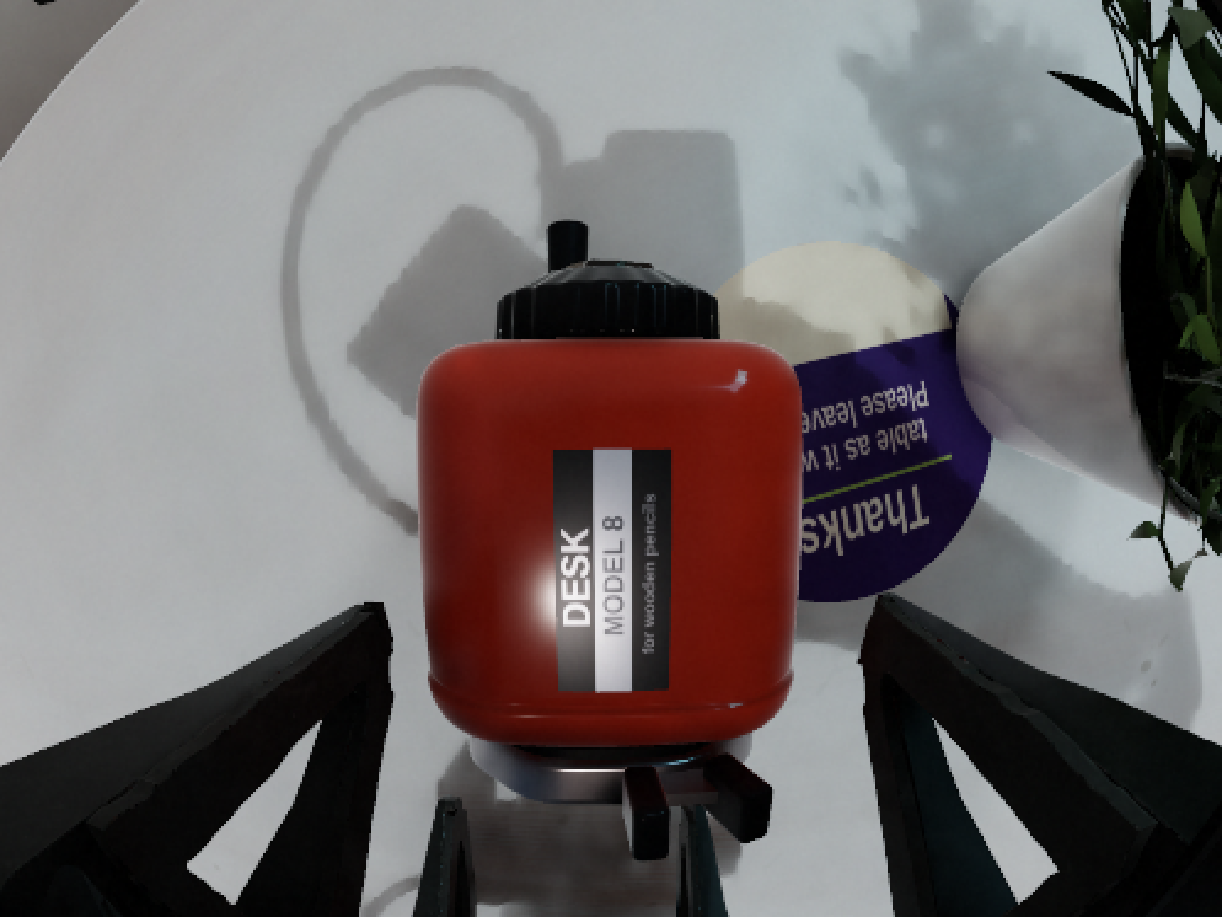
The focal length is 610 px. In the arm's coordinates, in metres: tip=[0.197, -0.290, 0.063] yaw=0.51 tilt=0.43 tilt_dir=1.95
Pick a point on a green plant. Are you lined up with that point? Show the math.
Green plant: pixel (1181, 310)
Going straight down, the gripper lands at: (614, 558)
Gap right in the image: about 0.144 m
Gap up in the image: about 0.060 m
Image right, in the arm's axes = (cos(yaw), sin(yaw)) = (cos(0.51), sin(0.51)) = (0.873, 0.488)
Image up, in the arm's axes = (-sin(yaw), cos(yaw)) = (-0.488, 0.873)
Move = gap right * image right + gap up * image up = 0.144 * (0.873, 0.488) + 0.060 * (-0.488, 0.873) = (0.096, 0.123) m
Goal = tip + move = (0.197, -0.290) + (0.096, 0.123) = (0.293, -0.167) m
Distance to move = sqrt(0.096^2 + 0.123^2) = 0.156 m
Lined up (within 0.02 m)? 0.156 >= 0.02, so no
